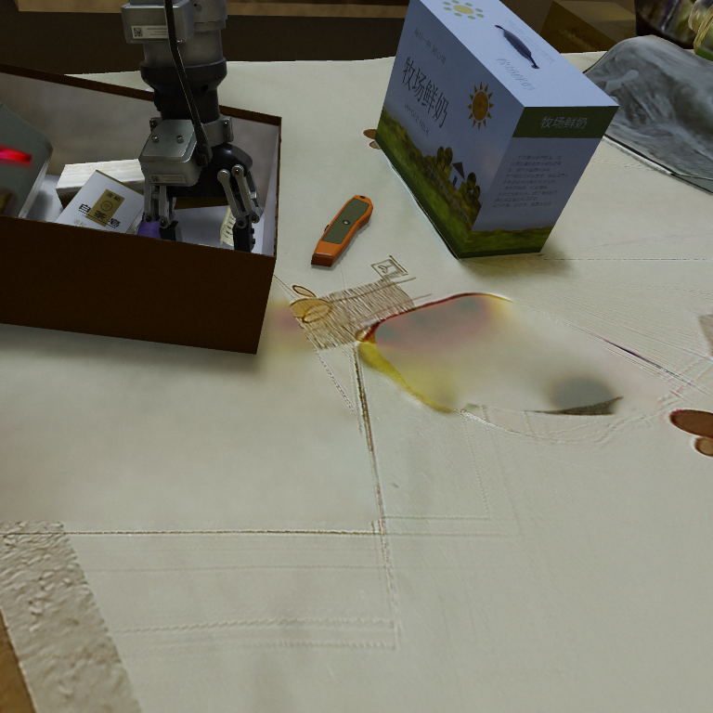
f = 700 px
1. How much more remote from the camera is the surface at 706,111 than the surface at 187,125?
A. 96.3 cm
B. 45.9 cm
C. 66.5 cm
C
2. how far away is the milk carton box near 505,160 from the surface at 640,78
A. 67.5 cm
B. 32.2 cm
A
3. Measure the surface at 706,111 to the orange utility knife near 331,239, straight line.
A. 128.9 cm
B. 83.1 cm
B
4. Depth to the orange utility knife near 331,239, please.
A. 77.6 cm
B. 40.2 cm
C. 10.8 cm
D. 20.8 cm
A
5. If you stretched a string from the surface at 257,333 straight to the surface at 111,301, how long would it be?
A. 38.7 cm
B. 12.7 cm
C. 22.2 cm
B
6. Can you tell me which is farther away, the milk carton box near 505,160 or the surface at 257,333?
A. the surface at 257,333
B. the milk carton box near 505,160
B
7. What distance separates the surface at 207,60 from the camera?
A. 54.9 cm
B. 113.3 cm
A
